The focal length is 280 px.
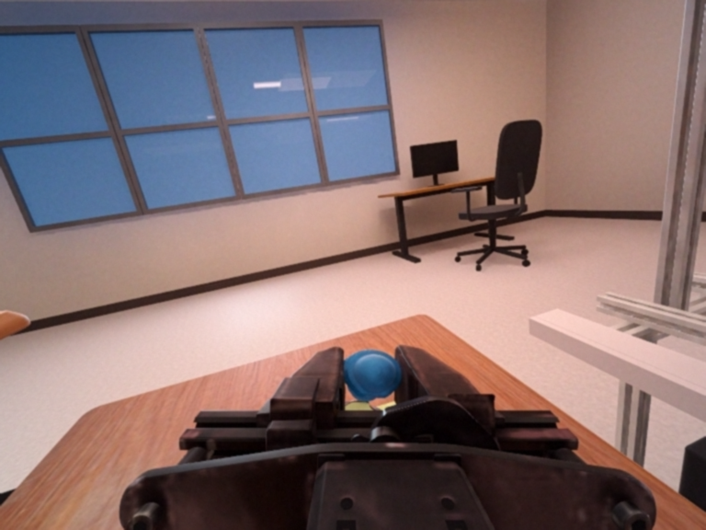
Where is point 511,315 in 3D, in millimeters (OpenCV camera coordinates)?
(898, 284, 1595)

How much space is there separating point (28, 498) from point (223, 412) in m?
0.261

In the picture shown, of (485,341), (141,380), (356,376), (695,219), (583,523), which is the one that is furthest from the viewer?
(141,380)

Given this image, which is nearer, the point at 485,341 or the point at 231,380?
the point at 231,380

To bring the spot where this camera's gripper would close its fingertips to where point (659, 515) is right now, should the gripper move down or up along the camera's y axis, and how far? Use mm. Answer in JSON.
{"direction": "down", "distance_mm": 73}

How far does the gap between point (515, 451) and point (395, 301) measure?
2009mm

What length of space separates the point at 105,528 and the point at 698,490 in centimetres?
59.0

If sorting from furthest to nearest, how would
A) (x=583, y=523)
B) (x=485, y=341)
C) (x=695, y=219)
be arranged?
(x=485, y=341) > (x=695, y=219) > (x=583, y=523)

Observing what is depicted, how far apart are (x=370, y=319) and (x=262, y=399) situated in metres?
1.592

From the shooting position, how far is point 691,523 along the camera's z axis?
0.131 meters

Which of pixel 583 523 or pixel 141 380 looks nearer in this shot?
pixel 583 523

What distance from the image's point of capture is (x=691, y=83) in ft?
0.844

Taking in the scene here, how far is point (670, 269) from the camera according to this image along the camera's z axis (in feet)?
0.983

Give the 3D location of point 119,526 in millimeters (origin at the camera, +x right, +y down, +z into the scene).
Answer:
(-143, 159, 172)

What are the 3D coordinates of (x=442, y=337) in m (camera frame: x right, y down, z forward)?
(0.101, 0.082, 0.318)

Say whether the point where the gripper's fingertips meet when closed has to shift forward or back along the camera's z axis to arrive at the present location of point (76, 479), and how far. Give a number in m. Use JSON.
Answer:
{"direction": "forward", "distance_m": 0.090}

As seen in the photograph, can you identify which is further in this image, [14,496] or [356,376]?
[14,496]

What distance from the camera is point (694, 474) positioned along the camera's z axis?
33.2cm

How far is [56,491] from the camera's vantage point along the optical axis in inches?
7.99

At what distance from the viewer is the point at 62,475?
21.6 cm

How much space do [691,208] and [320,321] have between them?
1798 mm

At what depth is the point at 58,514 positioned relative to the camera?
18.6cm

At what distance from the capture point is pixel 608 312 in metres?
0.326

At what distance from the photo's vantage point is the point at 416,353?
106mm

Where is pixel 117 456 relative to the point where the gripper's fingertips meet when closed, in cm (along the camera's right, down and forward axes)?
(-19.6, 10.6, 10.5)

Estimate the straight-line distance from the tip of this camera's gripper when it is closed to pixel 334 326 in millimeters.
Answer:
1743

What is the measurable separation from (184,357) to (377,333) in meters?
1.819
